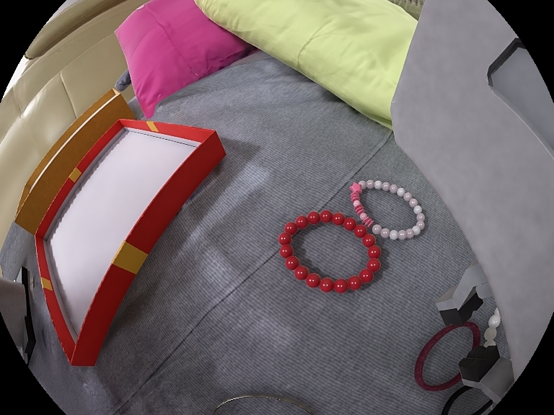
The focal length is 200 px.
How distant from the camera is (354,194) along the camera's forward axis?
14.6 cm

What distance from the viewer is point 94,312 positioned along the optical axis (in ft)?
0.341

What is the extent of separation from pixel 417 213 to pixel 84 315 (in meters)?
0.328

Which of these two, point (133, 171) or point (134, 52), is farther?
point (134, 52)

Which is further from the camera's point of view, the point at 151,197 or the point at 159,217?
the point at 151,197

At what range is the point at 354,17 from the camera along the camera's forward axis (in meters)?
0.174

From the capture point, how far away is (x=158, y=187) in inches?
7.49

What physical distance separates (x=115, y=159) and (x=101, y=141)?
2.76 inches

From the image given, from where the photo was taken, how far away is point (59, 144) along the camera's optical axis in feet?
0.936

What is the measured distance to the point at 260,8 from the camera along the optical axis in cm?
20.1

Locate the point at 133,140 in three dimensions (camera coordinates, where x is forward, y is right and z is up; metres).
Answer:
(0.259, -0.230, 0.107)

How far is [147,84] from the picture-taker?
273 mm

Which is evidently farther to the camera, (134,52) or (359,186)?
(134,52)

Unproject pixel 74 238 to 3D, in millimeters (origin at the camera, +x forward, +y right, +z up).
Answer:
(177, -275, -42)

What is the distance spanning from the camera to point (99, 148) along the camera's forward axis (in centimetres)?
25.2

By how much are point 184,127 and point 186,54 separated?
223mm

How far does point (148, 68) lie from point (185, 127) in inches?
9.40

